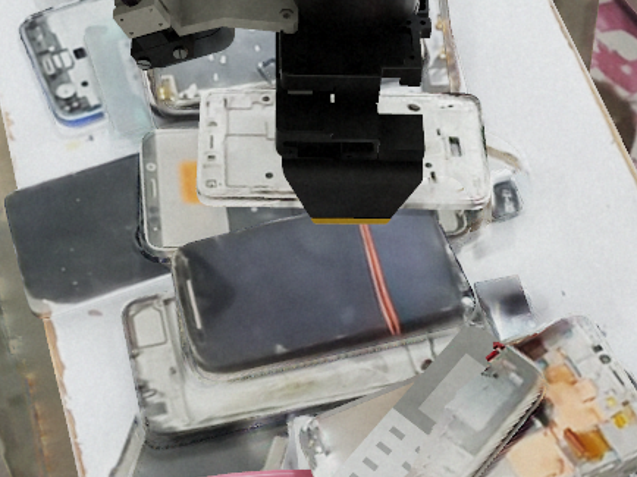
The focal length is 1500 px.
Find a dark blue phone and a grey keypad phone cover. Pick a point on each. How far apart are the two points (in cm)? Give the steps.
Dark blue phone: pixel (269, 320), depth ≈ 68.9 cm
Grey keypad phone cover: pixel (433, 463), depth ≈ 63.1 cm
Offset across the image ≈ 9.1 cm
Depth offset = 68.9 - 63.1 = 5.8 cm
Total distance = √(offset across the image² + depth offset²) = √(9.1² + 5.8²) = 10.8 cm
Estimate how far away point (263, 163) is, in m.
0.732
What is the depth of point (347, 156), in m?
0.635
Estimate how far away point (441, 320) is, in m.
0.696
